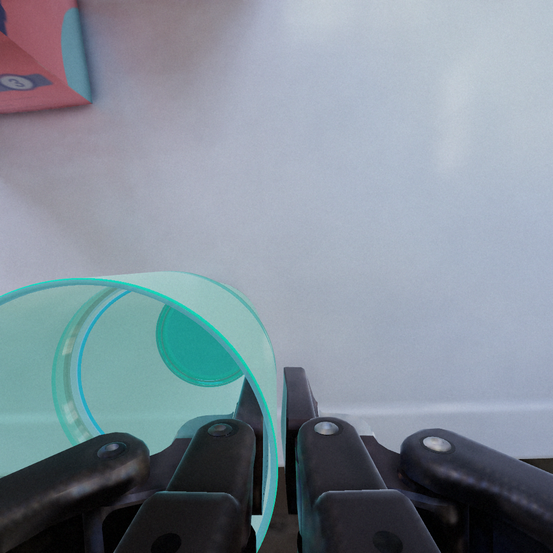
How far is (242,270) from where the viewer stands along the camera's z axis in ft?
0.702

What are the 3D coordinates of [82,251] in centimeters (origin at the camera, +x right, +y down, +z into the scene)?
(-12.0, -1.6, 21.1)

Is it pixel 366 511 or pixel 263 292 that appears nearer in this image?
pixel 366 511

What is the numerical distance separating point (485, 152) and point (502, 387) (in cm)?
15.3

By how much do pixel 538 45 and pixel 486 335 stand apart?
0.586ft

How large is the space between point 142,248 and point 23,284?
0.078m

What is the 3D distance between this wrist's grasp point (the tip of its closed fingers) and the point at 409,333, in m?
0.140

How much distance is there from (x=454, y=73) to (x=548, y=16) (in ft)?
0.211

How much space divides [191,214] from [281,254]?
0.061 meters

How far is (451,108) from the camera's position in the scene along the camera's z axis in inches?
8.14

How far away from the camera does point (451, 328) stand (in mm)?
221

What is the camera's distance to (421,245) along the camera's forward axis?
8.46 inches

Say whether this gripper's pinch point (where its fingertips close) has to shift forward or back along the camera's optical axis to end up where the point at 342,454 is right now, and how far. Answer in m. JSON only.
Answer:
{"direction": "back", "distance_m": 0.053}

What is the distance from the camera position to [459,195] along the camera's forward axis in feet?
0.696

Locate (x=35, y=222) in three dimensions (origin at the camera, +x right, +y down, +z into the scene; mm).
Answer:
(-147, -33, 208)

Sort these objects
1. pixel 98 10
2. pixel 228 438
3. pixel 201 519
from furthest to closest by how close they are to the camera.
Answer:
1. pixel 98 10
2. pixel 228 438
3. pixel 201 519

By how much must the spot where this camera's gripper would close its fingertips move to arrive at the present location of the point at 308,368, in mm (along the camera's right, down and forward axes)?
(21, 20, 111)

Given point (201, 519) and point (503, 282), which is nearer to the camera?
point (201, 519)

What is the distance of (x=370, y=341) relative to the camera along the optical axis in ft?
0.723

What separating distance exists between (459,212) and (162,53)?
20.4cm

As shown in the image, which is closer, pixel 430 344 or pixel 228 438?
pixel 228 438

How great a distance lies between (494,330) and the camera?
0.222 metres

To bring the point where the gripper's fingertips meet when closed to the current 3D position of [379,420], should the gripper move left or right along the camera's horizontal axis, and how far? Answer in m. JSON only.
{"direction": "right", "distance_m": 0.068}

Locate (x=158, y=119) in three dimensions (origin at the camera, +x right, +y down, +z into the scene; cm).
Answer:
(-7.1, -9.4, 20.4)

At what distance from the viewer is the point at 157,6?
19.7cm

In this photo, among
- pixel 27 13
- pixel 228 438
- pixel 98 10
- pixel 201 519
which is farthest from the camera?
pixel 98 10

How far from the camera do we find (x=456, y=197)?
212mm
